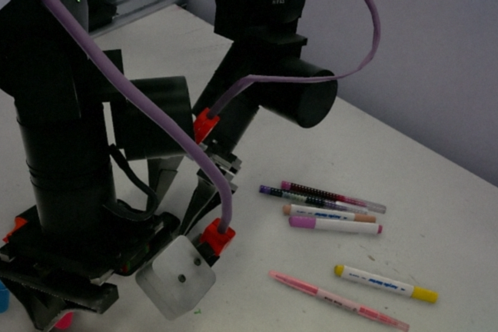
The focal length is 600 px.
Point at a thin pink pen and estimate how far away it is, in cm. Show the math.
Position in the image: (307, 289)
Endpoints: (269, 272), (378, 316)
Size in the image = √((378 - 269)² + (316 - 272)²) = 118 px
True size ≈ 12.4 cm
Distance from the camera = focal length × true size / size in the image = 600 × 12.4 / 118 = 63.1 cm
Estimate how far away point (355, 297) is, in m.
0.66
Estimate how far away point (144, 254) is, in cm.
44.7
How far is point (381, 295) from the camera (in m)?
0.67
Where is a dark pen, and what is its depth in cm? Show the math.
Position in the image: (330, 206)
Endpoints: (258, 188), (336, 206)
Size in the image = √((336 - 258)² + (206 - 188)²) = 80 px
True size ≈ 10.2 cm
Distance from the camera = focal length × true size / size in the image = 600 × 10.2 / 80 = 76.5 cm
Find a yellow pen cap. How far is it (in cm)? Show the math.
Position in the image: (426, 293)
Endpoints: (413, 291), (437, 298)
Size in the image = √((437 - 413)² + (298 - 291)²) = 25 px
True size ≈ 2.9 cm
Distance from the camera = focal length × true size / size in the image = 600 × 2.9 / 25 = 69.6 cm
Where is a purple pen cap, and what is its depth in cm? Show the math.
Position in the image: (294, 219)
Endpoints: (288, 221), (315, 223)
Size in the image = √((315 - 288)² + (223 - 221)²) = 27 px
True size ≈ 3.3 cm
Distance from the camera = focal length × true size / size in the image = 600 × 3.3 / 27 = 73.3 cm
